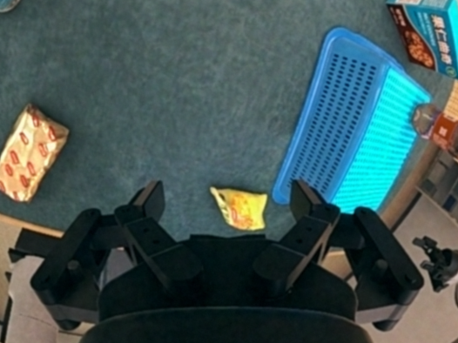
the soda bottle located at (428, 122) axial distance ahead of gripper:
129 millimeters.
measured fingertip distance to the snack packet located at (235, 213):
224 millimeters.
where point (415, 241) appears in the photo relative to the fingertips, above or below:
Below.
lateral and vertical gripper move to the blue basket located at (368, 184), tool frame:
259 millimeters to the right; 82 millimeters down.
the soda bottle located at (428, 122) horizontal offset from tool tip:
324 millimeters to the right.
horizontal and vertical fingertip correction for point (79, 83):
187 millimeters to the left; 84 millimeters up.
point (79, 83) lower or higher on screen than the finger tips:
Higher.
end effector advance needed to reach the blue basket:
189 millimeters.
